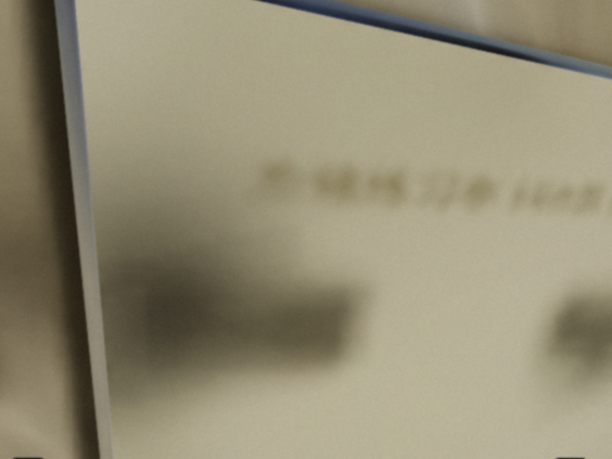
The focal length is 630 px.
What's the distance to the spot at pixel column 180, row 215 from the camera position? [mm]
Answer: 105 mm
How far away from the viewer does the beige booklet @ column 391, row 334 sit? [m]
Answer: 0.144 m
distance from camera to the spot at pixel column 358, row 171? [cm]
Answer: 11.7 cm
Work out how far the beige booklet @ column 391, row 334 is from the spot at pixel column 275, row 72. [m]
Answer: 0.071 m
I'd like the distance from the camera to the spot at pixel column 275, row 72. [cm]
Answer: 9.9 cm
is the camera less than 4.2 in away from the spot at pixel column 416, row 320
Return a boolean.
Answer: false
